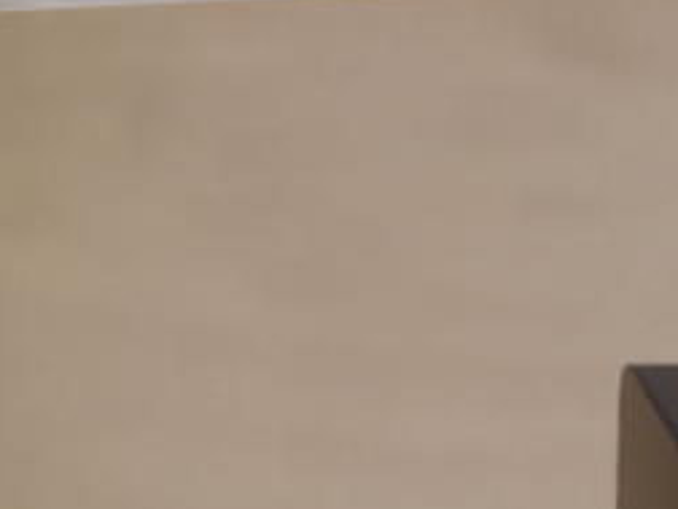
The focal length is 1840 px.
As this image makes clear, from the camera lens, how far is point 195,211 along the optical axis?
291 mm

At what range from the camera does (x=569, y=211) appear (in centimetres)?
28.0

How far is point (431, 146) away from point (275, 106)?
2.6 cm

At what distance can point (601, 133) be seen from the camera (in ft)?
0.92

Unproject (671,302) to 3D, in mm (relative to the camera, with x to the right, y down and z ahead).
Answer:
(50, 7, 277)

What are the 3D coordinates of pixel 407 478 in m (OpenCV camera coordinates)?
(0.011, 0.034, 0.284)

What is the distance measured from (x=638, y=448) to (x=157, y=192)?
196mm

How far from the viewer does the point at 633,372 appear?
0.10 meters

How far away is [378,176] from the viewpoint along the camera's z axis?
0.28 metres

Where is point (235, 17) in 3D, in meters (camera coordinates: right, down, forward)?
(-0.016, -0.037, 0.290)

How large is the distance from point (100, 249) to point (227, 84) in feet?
0.11

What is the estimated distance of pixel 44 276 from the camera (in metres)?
0.29

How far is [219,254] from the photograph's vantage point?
0.952 ft

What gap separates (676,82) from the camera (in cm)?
27.7

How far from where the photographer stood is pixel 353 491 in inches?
11.26

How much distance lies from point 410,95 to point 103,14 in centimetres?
5.1
